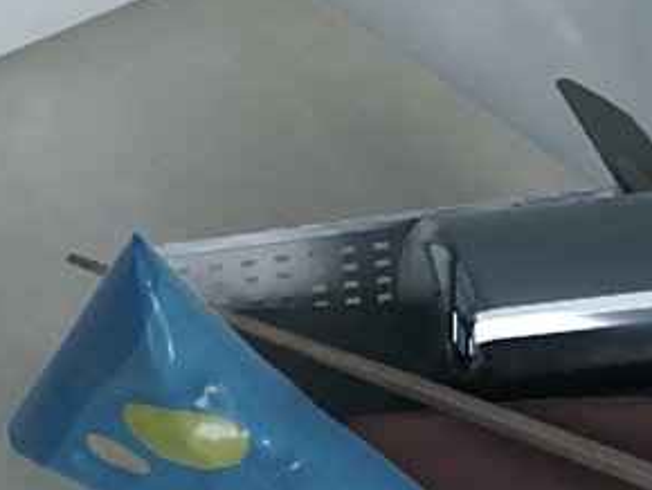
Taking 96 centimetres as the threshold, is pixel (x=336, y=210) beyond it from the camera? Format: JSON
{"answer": false}
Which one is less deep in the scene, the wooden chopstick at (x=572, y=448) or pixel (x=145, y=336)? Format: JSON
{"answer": "pixel (x=145, y=336)"}
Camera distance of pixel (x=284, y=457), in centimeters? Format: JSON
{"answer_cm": 38.1}
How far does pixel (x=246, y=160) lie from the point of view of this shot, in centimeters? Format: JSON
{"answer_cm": 71.2}
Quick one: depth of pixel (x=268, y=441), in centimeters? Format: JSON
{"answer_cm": 37.6}
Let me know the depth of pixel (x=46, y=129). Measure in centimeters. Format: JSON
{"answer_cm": 74.3}
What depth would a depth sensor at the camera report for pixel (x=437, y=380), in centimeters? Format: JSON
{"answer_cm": 45.6}
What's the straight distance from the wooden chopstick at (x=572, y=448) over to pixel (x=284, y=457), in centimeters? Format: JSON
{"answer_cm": 8.6}
